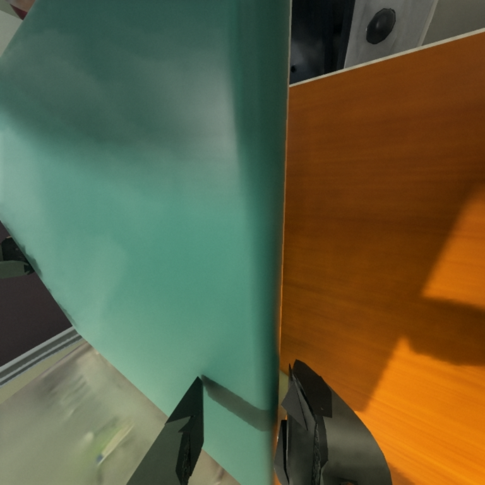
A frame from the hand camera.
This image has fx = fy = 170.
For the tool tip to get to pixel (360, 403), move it 160 mm to the right, 146 mm down and 118 mm forward.
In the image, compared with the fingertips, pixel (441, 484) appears lower.
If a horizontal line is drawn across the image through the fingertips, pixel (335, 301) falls above it.
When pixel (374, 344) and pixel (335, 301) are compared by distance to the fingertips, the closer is pixel (335, 301).
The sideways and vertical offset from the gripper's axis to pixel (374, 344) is 149 mm to the right and 40 mm down.
